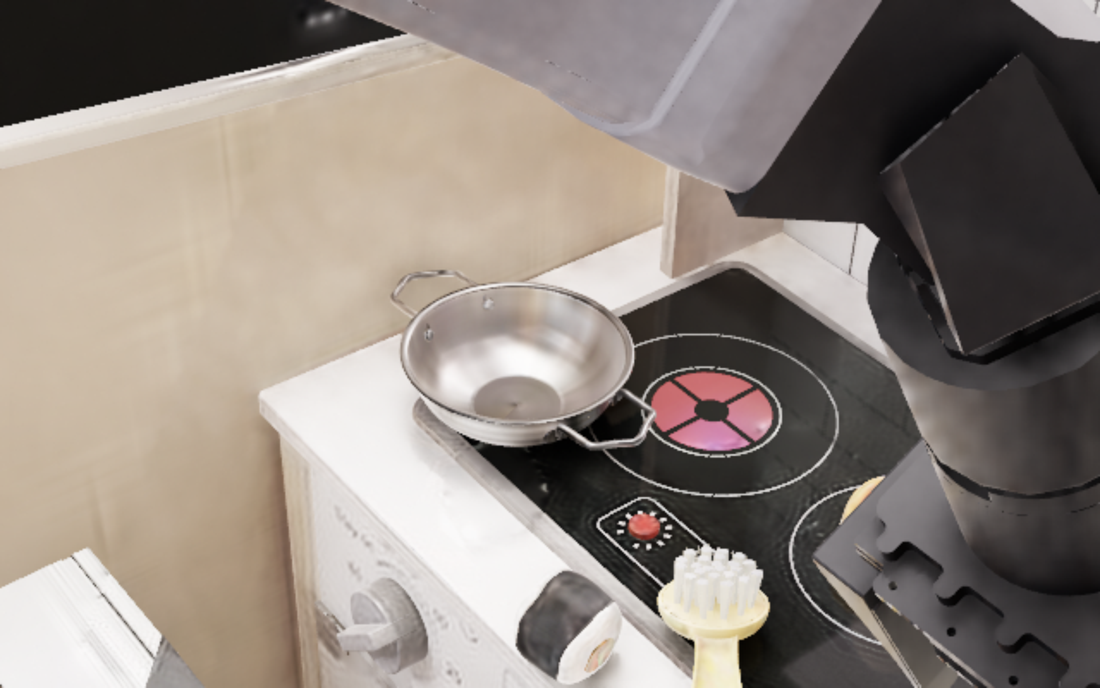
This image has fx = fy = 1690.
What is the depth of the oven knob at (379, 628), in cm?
68.0
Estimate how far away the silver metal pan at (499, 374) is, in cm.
69.7
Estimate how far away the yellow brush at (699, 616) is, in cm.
60.1
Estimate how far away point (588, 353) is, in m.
0.724
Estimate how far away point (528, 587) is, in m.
0.635
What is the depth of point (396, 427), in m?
0.706
